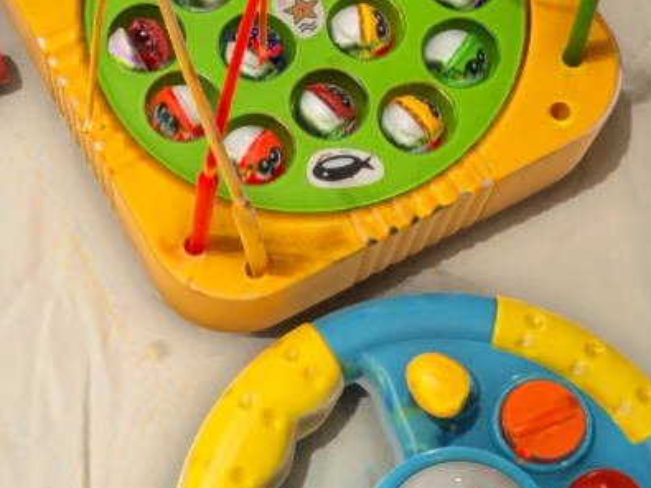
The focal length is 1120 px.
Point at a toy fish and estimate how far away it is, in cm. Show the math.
Location: (445, 53)
Edges: (454, 30), (454, 86)
Size in pixels = 86 - 30 = 56 px
Actual size ≈ 1.7 cm
Distance = focal length · actual size / size in pixels = 1120 · 1.7 / 56 = 34.0 cm
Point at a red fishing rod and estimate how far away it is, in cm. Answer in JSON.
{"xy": [249, 14], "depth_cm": 21.9}
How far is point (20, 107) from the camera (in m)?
0.374
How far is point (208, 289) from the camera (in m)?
0.326
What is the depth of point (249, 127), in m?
0.340
